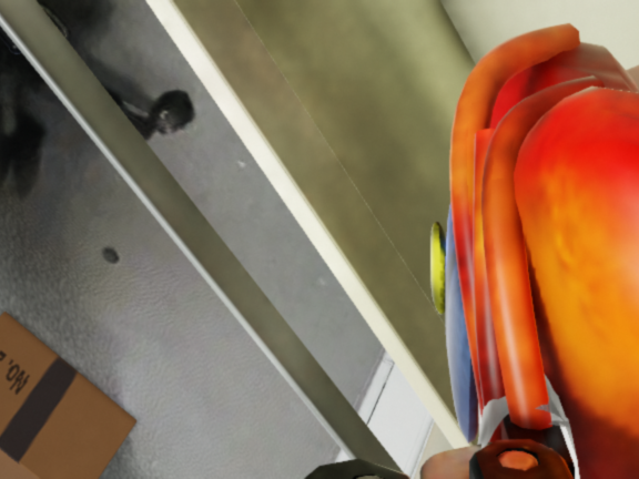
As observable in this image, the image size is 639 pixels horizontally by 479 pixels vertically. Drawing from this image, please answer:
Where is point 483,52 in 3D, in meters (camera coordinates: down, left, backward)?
(-0.083, -0.073, -0.441)

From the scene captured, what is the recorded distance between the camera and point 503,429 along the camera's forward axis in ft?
0.450

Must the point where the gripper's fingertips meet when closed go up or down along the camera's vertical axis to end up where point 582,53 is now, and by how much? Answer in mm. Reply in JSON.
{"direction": "up", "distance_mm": 59}

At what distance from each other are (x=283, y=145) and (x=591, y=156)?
0.203 m

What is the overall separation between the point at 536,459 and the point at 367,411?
134.3cm

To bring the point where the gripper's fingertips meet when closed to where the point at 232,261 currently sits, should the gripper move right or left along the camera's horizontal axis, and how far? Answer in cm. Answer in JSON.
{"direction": "left", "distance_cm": 6.7}

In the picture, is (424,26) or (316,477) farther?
(424,26)

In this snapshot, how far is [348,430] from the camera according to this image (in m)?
0.285

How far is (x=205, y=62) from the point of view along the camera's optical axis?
29.8 cm

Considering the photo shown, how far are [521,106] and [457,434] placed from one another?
9.30 inches

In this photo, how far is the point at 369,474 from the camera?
11.9 centimetres

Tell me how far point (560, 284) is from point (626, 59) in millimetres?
319

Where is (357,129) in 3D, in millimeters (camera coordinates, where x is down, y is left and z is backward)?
(-39, -14, -354)

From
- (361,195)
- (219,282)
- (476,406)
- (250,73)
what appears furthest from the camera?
(361,195)

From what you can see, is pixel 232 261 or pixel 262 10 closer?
pixel 232 261

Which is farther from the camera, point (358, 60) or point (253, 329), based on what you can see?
point (358, 60)

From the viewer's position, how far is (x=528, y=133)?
0.138 metres

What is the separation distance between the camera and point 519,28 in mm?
428

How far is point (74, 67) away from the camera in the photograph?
0.236m

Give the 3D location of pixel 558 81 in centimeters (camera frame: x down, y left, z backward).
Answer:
(-2.6, -3.9, -16.1)

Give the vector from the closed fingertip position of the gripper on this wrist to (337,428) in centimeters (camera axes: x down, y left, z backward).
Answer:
(2.6, 3.9, -11.6)

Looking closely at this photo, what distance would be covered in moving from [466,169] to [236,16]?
0.183 metres

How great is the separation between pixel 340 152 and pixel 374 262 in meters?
0.040

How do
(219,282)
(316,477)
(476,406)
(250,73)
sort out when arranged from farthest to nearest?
(250,73)
(219,282)
(476,406)
(316,477)

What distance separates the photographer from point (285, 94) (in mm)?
324

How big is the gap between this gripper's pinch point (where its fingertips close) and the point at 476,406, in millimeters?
19

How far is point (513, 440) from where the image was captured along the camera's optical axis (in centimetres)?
12.5
